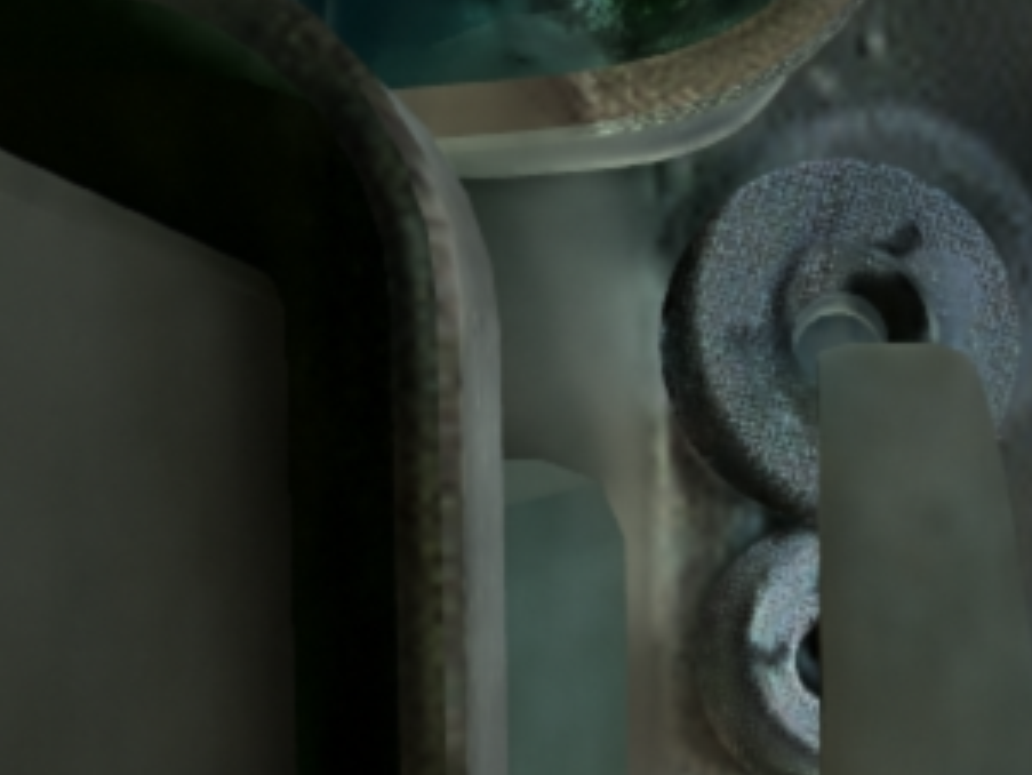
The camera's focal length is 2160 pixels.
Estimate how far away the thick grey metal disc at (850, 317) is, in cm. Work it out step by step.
Physical size ≈ 13.0 cm
Edge pixels: (672, 406), (993, 246)
Size in pixels = √((993 − 672)² + (406 − 246)²) = 359 px
Distance from the camera = focal length × physical size ÷ size in pixels = 2160 × 13.0 ÷ 359 = 78.2 cm
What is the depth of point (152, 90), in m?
0.350
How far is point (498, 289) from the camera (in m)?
0.848
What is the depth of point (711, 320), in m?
0.784
